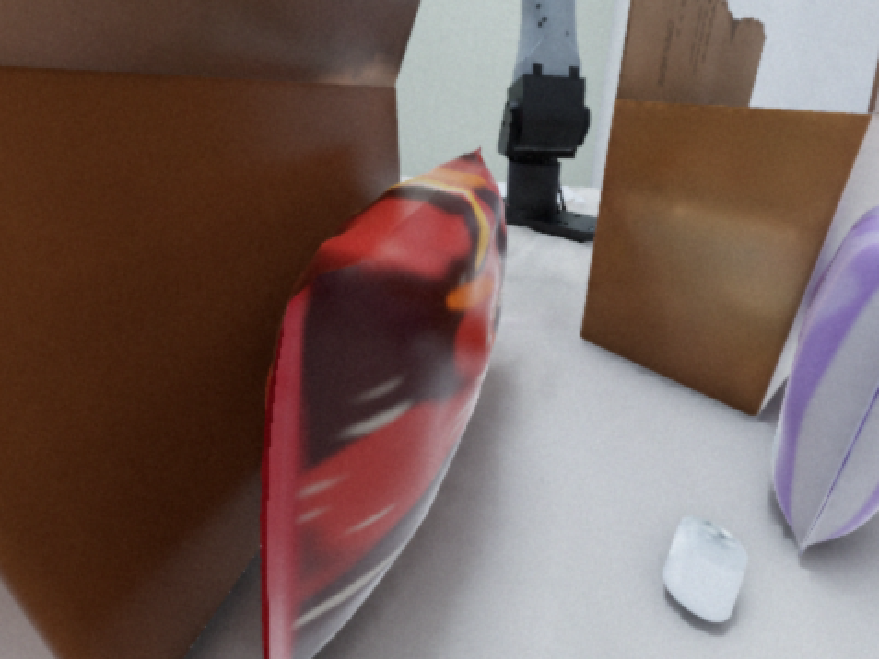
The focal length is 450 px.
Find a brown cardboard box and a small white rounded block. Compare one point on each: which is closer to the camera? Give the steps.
Brown cardboard box: pixel (693, 238), depth ≈ 21.9 cm
Small white rounded block: pixel (706, 566), depth ≈ 13.4 cm
Comparison: 13.4 < 21.9
Closer: small white rounded block
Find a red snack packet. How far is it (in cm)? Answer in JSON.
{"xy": [404, 326], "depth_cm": 8.4}
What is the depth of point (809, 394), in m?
0.145
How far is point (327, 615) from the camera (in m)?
0.106
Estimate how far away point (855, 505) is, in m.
0.145
